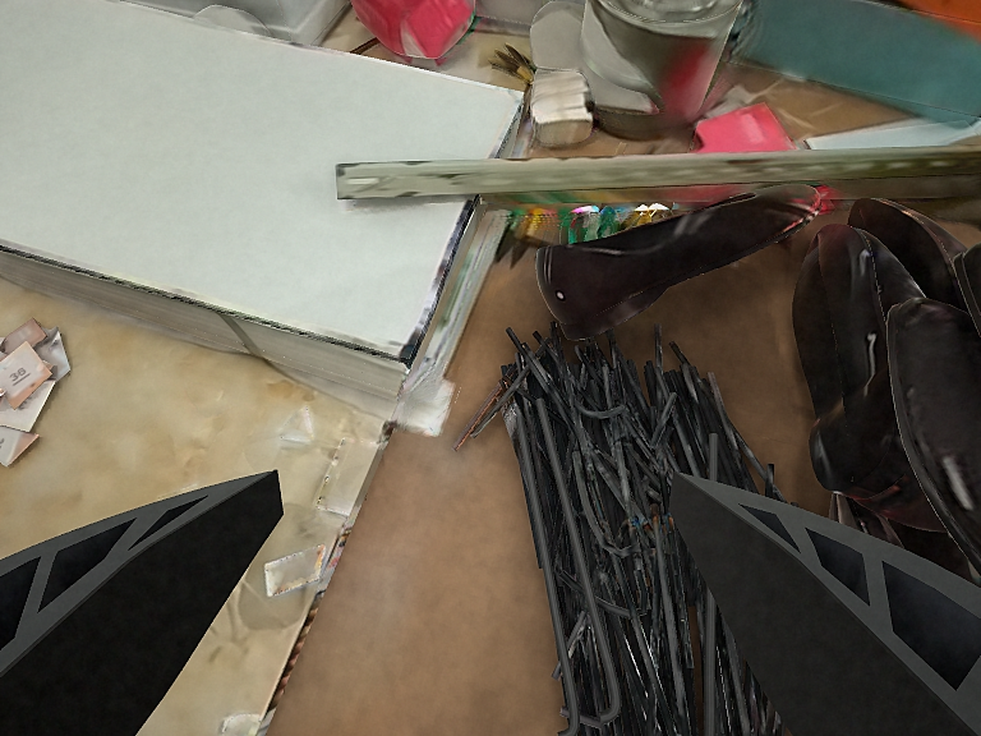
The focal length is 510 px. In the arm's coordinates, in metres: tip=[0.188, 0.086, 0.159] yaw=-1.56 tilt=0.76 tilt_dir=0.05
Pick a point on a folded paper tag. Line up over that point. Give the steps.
Folded paper tag: pixel (18, 378)
Where the gripper would land: (497, 579)
Error right in the picture ≈ -0.356 m
Error up in the picture ≈ 0.137 m
Picture right, in the arm's axes = (cos(yaw), sin(yaw)) = (cos(-1.56), sin(-1.56)) = (0.011, -1.000)
Picture up, in the arm's axes = (-sin(yaw), cos(yaw)) = (1.000, 0.011)
Move = error right × picture right + error up × picture up = -0.356 × (0.011, -1.000) + 0.137 × (1.000, 0.011) = (0.133, 0.358) m
Goal = tip + move = (0.188, 0.086) + (0.133, 0.358) = (0.321, 0.444) m
Distance to move = √(0.133² + 0.358²) = 0.382 m
Already lined up (within 0.02 m)? 0.382 ≥ 0.02, so no
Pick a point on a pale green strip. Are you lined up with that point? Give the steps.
Pale green strip: pixel (603, 174)
Where the gripper would land: (497, 579)
Error right in the picture ≈ 0.084 m
Error up in the picture ≈ 0.283 m
Picture right, in the arm's axes = (cos(yaw), sin(yaw)) = (cos(-1.56), sin(-1.56)) = (0.011, -1.000)
Picture up, in the arm's axes = (-sin(yaw), cos(yaw)) = (1.000, 0.011)
Move = error right × picture right + error up × picture up = 0.084 × (0.011, -1.000) + 0.283 × (1.000, 0.011) = (0.284, -0.081) m
Goal = tip + move = (0.188, 0.086) + (0.284, -0.081) = (0.472, 0.005) m
Distance to move = √(0.284² + (-0.081)²) = 0.295 m
Lined up (within 0.02 m)? 0.295 ≥ 0.02, so no
